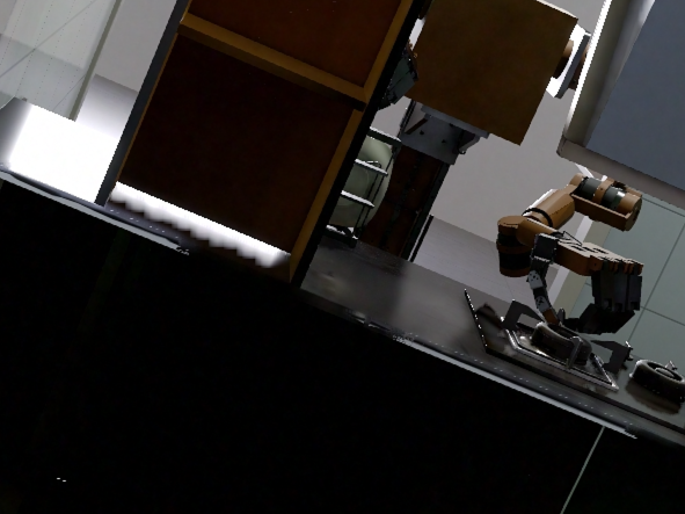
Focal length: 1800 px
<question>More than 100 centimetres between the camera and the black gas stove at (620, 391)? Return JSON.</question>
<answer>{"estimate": true}</answer>
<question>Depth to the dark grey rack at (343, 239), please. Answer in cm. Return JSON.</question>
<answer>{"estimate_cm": 337}</answer>
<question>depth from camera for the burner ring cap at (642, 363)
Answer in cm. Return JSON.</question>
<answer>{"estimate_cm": 327}</answer>
